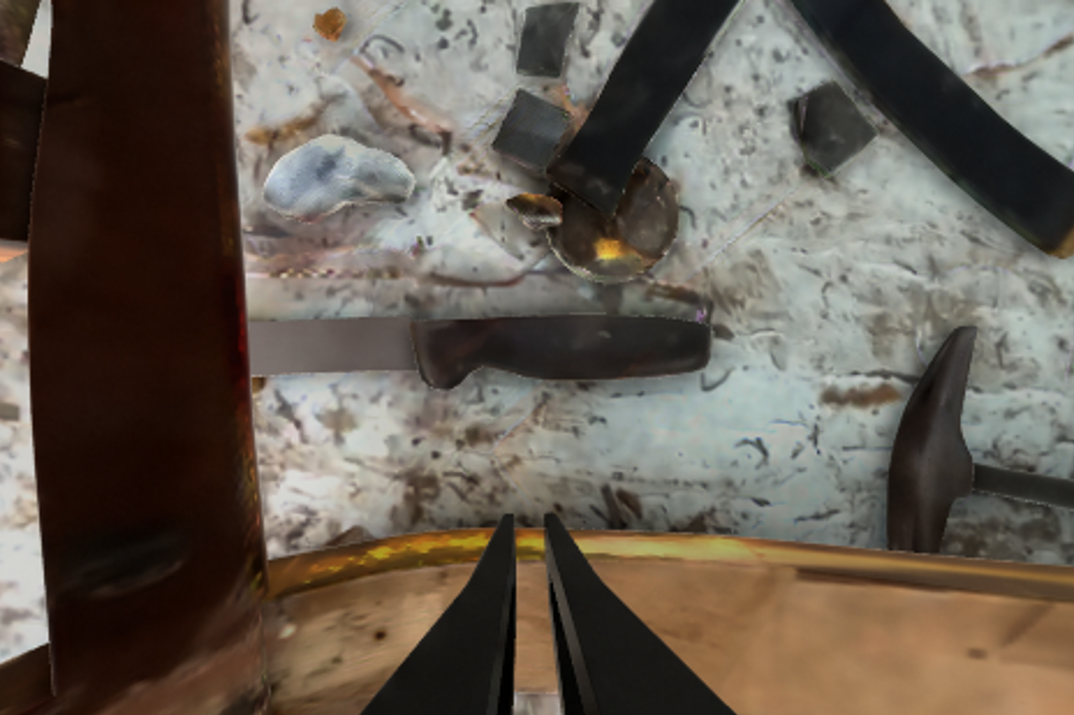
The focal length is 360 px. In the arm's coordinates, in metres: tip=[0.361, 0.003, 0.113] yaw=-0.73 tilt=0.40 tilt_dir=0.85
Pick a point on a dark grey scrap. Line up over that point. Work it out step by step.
Dark grey scrap: at (519, 139)
Spot straight below the gripper: (526, 460)
Gap right in the image ≈ 0.002 m
Gap up in the image ≈ 0.173 m
Image right, in the arm's axes = (cos(yaw), sin(yaw)) = (cos(-0.73), sin(-0.73)) = (0.745, -0.667)
Image up, in the arm's axes = (-sin(yaw), cos(yaw)) = (0.667, 0.745)
Move = gap right × image right + gap up × image up = 0.002 × (0.745, -0.667) + 0.173 × (0.667, 0.745) = (0.117, 0.128) m
Target = tip + move = (0.361, 0.003) + (0.117, 0.128) = (0.478, 0.131) m
Distance to move = √(0.117² + 0.128²) = 0.173 m
Lined up before the move (within 0.02 m)? 0.173 ≥ 0.02, so no
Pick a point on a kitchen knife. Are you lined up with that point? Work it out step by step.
Kitchen knife: at (505, 343)
Spot straight below the gripper: (526, 460)
Gap right in the image ≈ -0.009 m
Gap up in the image ≈ 0.062 m
Image right, in the arm's axes = (cos(yaw), sin(yaw)) = (cos(-0.73), sin(-0.73)) = (0.745, -0.667)
Image up, in the arm's axes = (-sin(yaw), cos(yaw)) = (0.667, 0.745)
Move = gap right × image right + gap up × image up = -0.009 × (0.745, -0.667) + 0.062 × (0.667, 0.745) = (0.035, 0.052) m
Target = tip + move = (0.361, 0.003) + (0.035, 0.052) = (0.396, 0.055) m
Distance to move = √(0.035² + 0.052²) = 0.063 m
Lined up (within 0.02 m)? 0.063 ≥ 0.02, so no
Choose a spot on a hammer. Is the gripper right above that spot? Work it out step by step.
Hammer: at (922, 454)
Spot straight below the gripper: (526, 460)
Gap right in the image ≈ 0.194 m
Gap up in the image ≈ 0.001 m
Image right, in the arm's axes = (cos(yaw), sin(yaw)) = (cos(-0.73), sin(-0.73)) = (0.745, -0.667)
Image up, in the arm's axes = (-sin(yaw), cos(yaw)) = (0.667, 0.745)
Move = gap right × image right + gap up × image up = 0.194 × (0.745, -0.667) + 0.001 × (0.667, 0.745) = (0.145, -0.129) m
Target = tip + move = (0.361, 0.003) + (0.145, -0.129) = (0.506, -0.126) m
Distance to move = √(0.145² + (-0.129)²) = 0.194 m
Lined up (within 0.02 m)? 0.194 ≥ 0.02, so no
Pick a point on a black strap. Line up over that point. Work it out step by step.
Black strap: at (850, 40)
Spot straight below the gripper: (526, 460)
Gap right in the image ≈ 0.180 m
Gap up in the image ≈ 0.217 m
Image right, in the arm's axes = (cos(yaw), sin(yaw)) = (cos(-0.73), sin(-0.73)) = (0.745, -0.667)
Image up, in the arm's axes = (-sin(yaw), cos(yaw)) = (0.667, 0.745)
Move = gap right × image right + gap up × image up = 0.180 × (0.745, -0.667) + 0.217 × (0.667, 0.745) = (0.279, 0.042) m
Target = tip + move = (0.361, 0.003) + (0.279, 0.042) = (0.640, 0.045) m
Distance to move = √(0.279² + 0.042²) = 0.282 m
Lined up before the move (within 0.02 m)? 0.282 ≥ 0.02, so no
